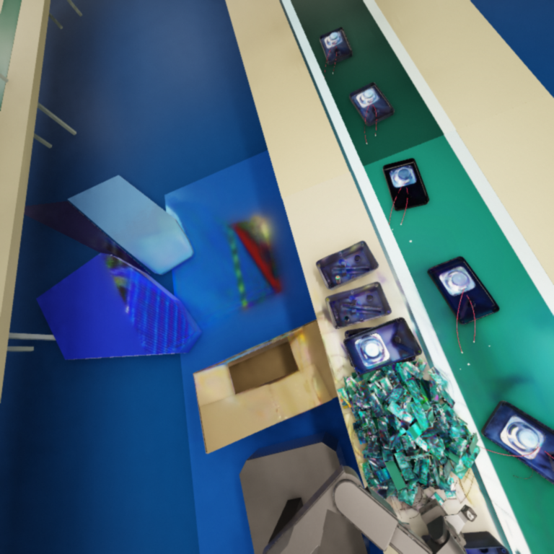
Query: How far into the scene is the dark plastic shell at (344, 313), counting from the camera? No need to be exact.
Result: 113 centimetres
Query: Distance, point (249, 335) to the brown cardboard box at (293, 362)? No need to be exact.
Result: 41 centimetres
Query: Please report the distance between the lens and the blue ribbed block at (166, 332). No need to be exact.
Result: 210 centimetres
Query: Farther one, the dark speaker housing at (503, 425) or point (545, 201)?
Result: point (545, 201)
Query: Can you tell me whether the brown cardboard box at (293, 362) or point (438, 175) is closer to the camera?
Result: point (438, 175)
